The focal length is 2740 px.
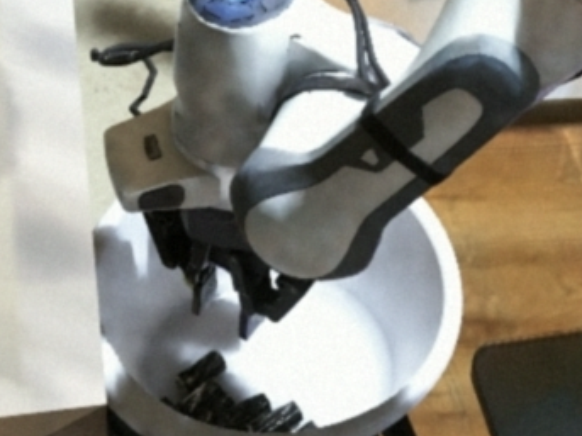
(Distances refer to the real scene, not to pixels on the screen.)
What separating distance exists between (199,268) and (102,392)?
33.45 inches

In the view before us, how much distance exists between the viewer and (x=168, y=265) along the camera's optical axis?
1.99 metres

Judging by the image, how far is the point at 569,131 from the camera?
3.46 metres

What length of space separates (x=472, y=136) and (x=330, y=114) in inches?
5.35

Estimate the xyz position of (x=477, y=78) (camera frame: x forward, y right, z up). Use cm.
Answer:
(157.9, 10.7, 8.0)

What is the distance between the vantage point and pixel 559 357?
2164mm

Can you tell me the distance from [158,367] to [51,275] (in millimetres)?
945

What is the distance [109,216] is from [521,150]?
149.6cm

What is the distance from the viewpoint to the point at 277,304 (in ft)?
6.37

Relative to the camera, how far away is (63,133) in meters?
1.19

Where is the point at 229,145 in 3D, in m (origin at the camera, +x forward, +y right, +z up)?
(1.799, -0.040, 0.048)

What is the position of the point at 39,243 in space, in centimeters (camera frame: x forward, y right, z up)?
(113.6, -10.4, -1.1)

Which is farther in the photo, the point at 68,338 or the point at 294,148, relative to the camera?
the point at 294,148

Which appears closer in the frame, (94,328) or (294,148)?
(94,328)

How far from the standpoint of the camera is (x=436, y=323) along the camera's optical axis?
1.98 m

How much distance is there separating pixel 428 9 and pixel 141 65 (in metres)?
0.93

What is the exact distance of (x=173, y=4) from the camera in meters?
2.39

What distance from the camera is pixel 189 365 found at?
2.07m

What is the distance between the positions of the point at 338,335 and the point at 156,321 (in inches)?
5.49

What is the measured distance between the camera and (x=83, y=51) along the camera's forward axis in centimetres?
234.6
